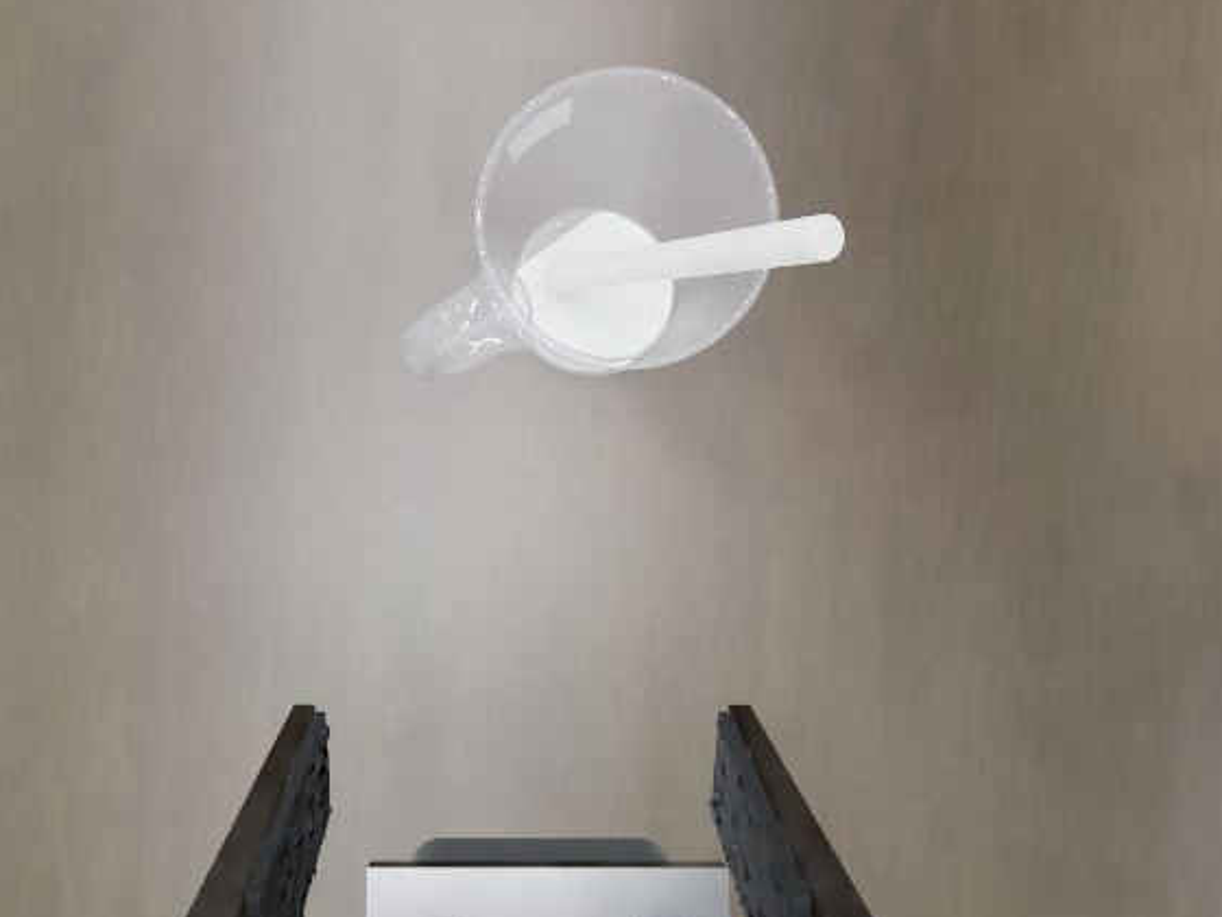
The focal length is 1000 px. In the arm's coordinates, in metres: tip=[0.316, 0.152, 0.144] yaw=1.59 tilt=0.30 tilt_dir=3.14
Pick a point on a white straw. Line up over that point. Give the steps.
White straw: at (598, 274)
Where the gripper would land: (508, 628)
Error right in the image ≈ 0.028 m
Error up in the image ≈ 0.122 m
Image right, in the arm's axes = (cos(yaw), sin(yaw)) = (cos(1.59), sin(1.59)) = (-0.019, 1.000)
Image up, in the arm's axes = (-sin(yaw), cos(yaw)) = (-1.000, -0.019)
Move = error right × image right + error up × image up = 0.028 × (-0.019, 1.000) + 0.122 × (-1.000, -0.019) = (-0.123, 0.026) m
New position = tip + move = (0.316, 0.152) + (-0.123, 0.026) = (0.193, 0.178) m
Distance to move = √((-0.123)² + 0.026²) = 0.126 m
Lined up before the move (within 0.02 m)? 0.126 ≥ 0.02, so no
